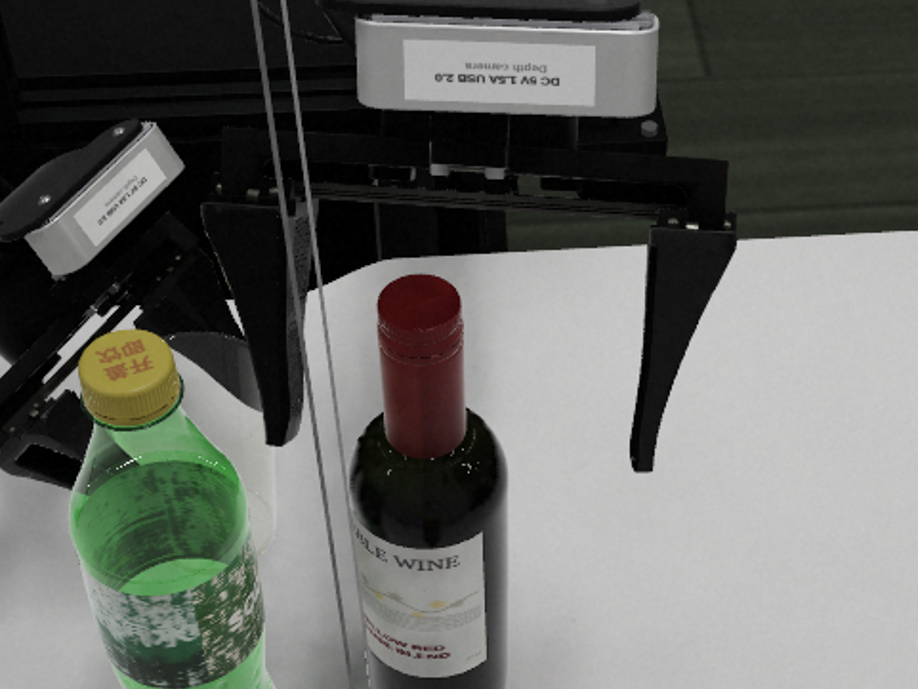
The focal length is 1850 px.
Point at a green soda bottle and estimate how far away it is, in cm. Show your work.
Pixel: (191, 609)
Endpoints: (84, 580), (255, 551)
Apparent size = √((255 − 84)² + (580 − 551)²) = 173 px
Real size ≈ 6.0 cm
Depth = focal length × real size / apparent size = 1850 × 6.0 / 173 = 64.2 cm
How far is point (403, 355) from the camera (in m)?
0.637
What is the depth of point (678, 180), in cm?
53.0
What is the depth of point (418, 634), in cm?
73.0
